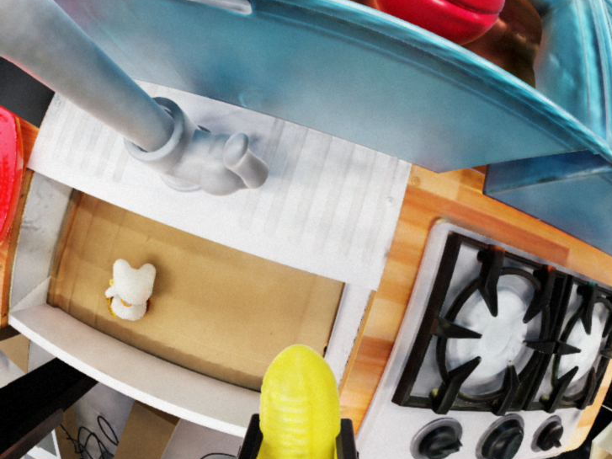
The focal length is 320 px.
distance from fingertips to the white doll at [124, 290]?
approx. 21.9 centimetres
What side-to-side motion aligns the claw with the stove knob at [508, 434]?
right by 17.8 centimetres
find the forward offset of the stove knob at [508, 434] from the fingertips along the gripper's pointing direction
approx. 9.4 centimetres
